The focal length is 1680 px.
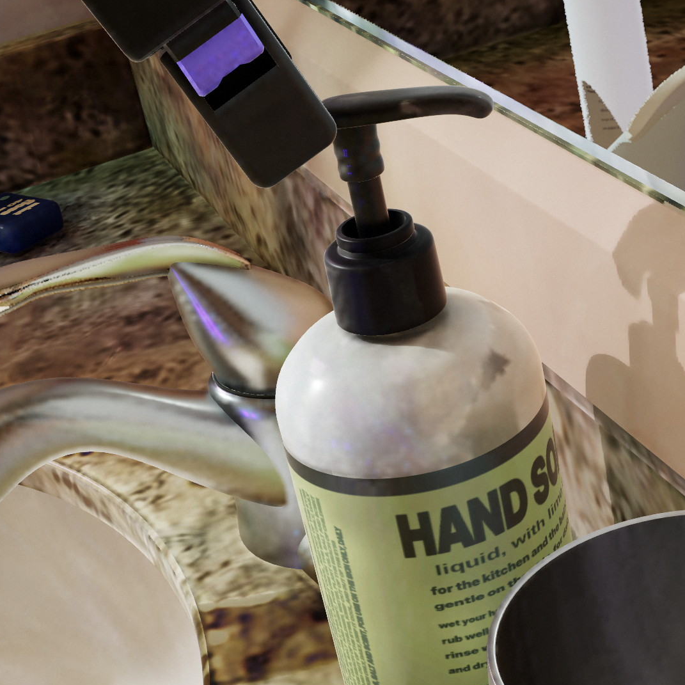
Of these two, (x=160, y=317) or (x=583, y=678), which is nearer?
(x=583, y=678)

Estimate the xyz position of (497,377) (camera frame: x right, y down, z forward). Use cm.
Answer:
(3.7, 0.8, 39.8)

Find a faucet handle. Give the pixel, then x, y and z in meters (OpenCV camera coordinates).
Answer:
[225,310], at (-0.037, -0.010, 0.528)

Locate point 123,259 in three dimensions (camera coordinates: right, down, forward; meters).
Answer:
(-0.067, -0.025, 0.518)

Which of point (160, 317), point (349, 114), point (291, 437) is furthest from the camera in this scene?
point (160, 317)

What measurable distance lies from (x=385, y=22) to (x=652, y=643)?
0.26 meters

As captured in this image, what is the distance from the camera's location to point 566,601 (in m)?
0.35

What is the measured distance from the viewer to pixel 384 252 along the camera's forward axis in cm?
39.7

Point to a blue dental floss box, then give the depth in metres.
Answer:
[15,221], 0.862 metres

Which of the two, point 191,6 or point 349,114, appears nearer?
point 191,6

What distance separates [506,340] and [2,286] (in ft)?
0.57

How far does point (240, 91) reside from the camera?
1.164 feet

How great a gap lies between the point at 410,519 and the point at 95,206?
1.774 feet

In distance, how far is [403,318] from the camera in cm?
39.9

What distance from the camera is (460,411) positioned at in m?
0.39

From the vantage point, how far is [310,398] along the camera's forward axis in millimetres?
403

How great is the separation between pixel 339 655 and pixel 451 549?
0.06m

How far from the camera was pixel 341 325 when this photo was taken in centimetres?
40.8

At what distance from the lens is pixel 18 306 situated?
0.51 m
